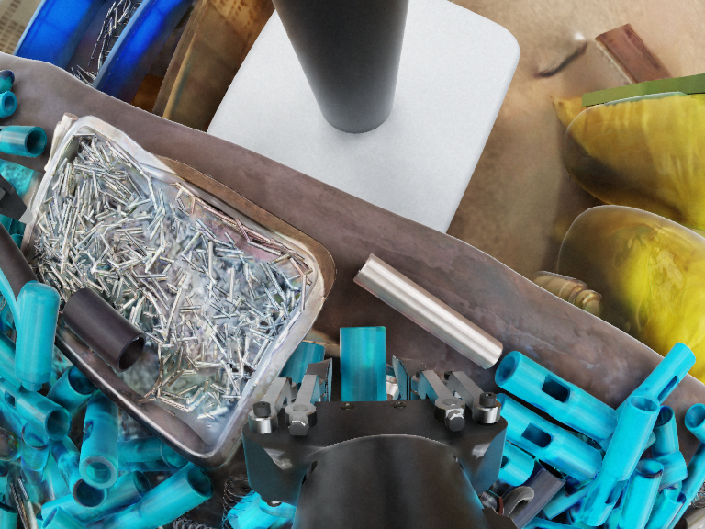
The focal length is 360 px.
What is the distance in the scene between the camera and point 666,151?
1.530 feet

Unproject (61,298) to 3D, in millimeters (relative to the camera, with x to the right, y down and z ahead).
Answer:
(-237, 27, 226)

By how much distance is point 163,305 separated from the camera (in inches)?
9.01

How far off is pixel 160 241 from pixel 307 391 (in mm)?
158

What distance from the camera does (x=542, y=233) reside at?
2.705 feet

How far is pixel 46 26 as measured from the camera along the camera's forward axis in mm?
433

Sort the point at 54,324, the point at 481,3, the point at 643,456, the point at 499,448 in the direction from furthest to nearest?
the point at 481,3 → the point at 643,456 → the point at 54,324 → the point at 499,448

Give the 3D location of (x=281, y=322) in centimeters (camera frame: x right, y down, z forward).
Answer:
(-4.5, 3.7, 22.2)

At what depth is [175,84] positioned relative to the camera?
23.88 inches

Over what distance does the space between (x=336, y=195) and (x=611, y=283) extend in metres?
0.598

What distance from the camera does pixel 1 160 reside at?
0.253 m

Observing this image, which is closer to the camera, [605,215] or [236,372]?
[236,372]

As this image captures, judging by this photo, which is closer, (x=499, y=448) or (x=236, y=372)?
(x=499, y=448)

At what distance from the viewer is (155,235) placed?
9.12 inches

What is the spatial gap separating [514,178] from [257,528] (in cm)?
87.1

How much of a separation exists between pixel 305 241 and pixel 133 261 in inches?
5.08

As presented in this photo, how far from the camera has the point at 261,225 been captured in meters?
0.211
